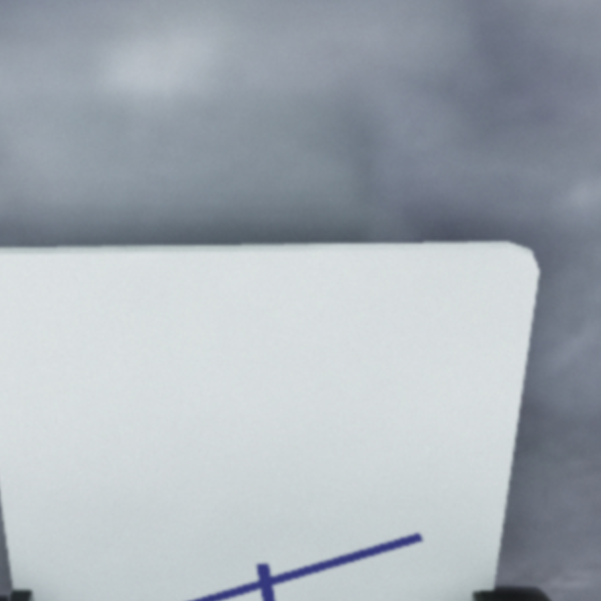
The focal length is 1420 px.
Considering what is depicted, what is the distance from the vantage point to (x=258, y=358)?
0.310 feet

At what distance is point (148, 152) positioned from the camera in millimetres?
103

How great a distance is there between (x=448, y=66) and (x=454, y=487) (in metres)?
0.030

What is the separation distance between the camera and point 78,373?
9.5 cm

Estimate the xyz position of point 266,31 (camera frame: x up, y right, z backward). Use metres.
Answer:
(0.018, -0.002, -0.097)

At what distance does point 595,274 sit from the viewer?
0.112 meters

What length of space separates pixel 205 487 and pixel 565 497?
4.1 cm

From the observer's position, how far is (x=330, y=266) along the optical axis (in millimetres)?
90

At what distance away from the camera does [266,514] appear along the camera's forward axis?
0.104 metres

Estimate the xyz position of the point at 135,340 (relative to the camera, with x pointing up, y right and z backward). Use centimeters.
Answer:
(-0.3, -1.1, -9.3)

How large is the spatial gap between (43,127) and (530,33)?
3.5 cm

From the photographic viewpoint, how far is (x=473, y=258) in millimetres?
89

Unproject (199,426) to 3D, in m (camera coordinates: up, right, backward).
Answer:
(-0.009, -0.007, -0.098)

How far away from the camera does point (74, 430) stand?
0.098 meters

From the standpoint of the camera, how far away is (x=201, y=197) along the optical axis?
0.346ft
